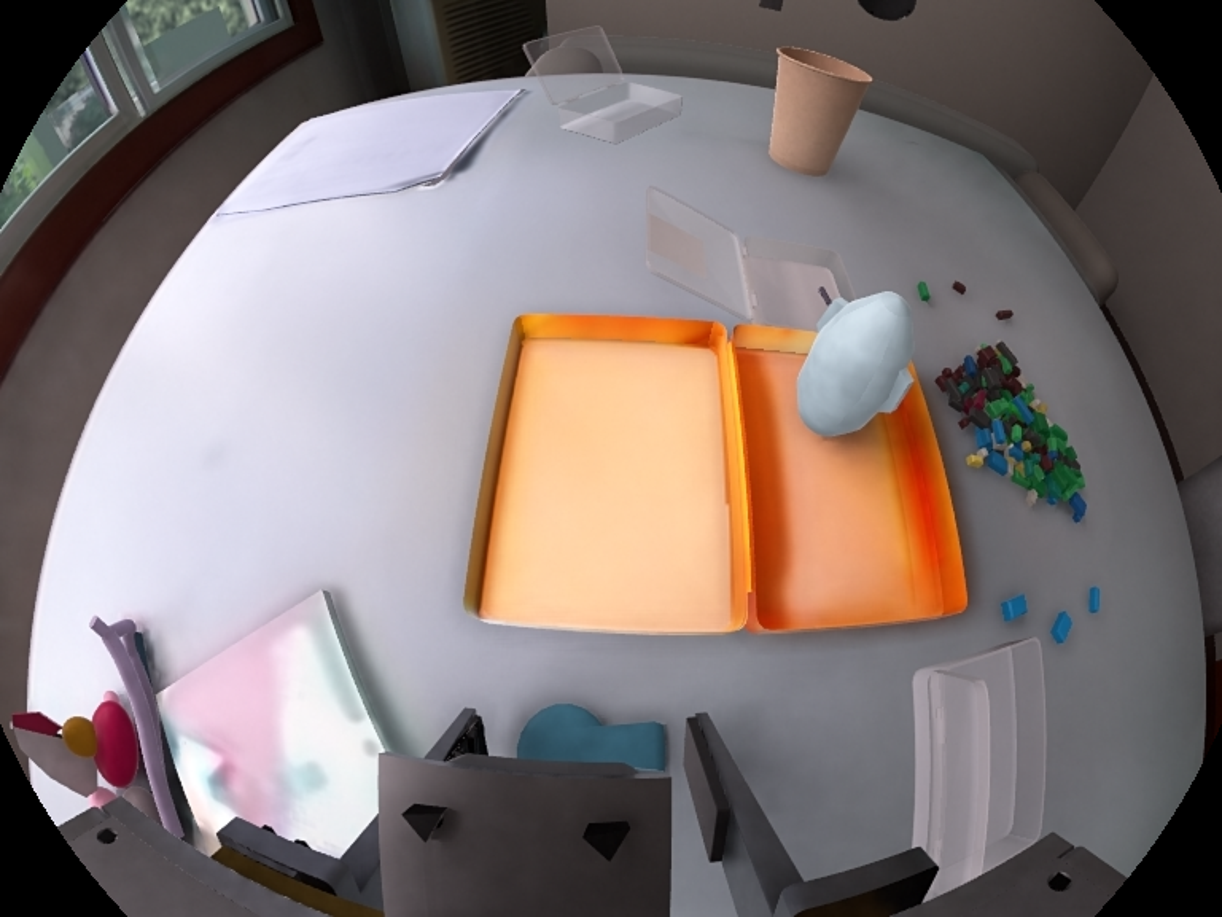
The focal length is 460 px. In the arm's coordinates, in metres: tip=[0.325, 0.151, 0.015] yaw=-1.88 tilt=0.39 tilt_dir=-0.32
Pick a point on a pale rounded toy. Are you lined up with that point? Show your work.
Pale rounded toy: at (850, 347)
Where the gripper would land: (585, 738)
Error right in the picture ≈ 0.089 m
Error up in the picture ≈ 0.119 m
Picture right, in the arm's axes = (cos(yaw), sin(yaw)) = (cos(-1.88), sin(-1.88)) = (-0.304, -0.953)
Picture up, in the arm's axes = (-sin(yaw), cos(yaw)) = (0.953, -0.304)
Move = error right · picture right + error up · picture up = 0.089 · (-0.304, -0.953) + 0.119 · (0.953, -0.304) = (0.086, -0.121) m
Goal = tip + move = (0.325, 0.151) + (0.086, -0.121) = (0.411, 0.030) m
Distance to move = √(0.086² + (-0.121)²) = 0.148 m
Lined up (within 0.02 m)? 0.148 ≥ 0.02, so no
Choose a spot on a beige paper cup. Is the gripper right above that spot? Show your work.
Beige paper cup: at (809, 144)
Where the gripper would land: (585, 738)
Error right in the picture ≈ 0.157 m
Error up in the picture ≈ 0.350 m
Picture right, in the arm's axes = (cos(yaw), sin(yaw)) = (cos(-1.88), sin(-1.88)) = (-0.304, -0.953)
Picture up, in the arm's axes = (-sin(yaw), cos(yaw)) = (0.953, -0.304)
Move = error right · picture right + error up · picture up = 0.157 · (-0.304, -0.953) + 0.350 · (0.953, -0.304) = (0.286, -0.256) m
Goal = tip + move = (0.325, 0.151) + (0.286, -0.256) = (0.611, -0.105) m
Distance to move = √(0.286² + (-0.256)²) = 0.384 m
Lined up (within 0.02 m)? 0.384 ≥ 0.02, so no
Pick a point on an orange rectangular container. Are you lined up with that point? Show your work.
Orange rectangular container: at (586, 529)
Where the gripper would land: (585, 738)
Error right in the picture ≈ 0.000 m
Error up in the picture ≈ 0.076 m
Picture right, in the arm's axes = (cos(yaw), sin(yaw)) = (cos(-1.88), sin(-1.88)) = (-0.304, -0.953)
Picture up, in the arm's axes = (-sin(yaw), cos(yaw)) = (0.953, -0.304)
Move = error right · picture right + error up · picture up = 0.000 · (-0.304, -0.953) + 0.076 · (0.953, -0.304) = (0.072, -0.023) m
Goal = tip + move = (0.325, 0.151) + (0.072, -0.023) = (0.397, 0.128) m
Distance to move = √(0.072² + (-0.023)²) = 0.076 m
Lined up (within 0.02 m)? 0.076 ≥ 0.02, so no
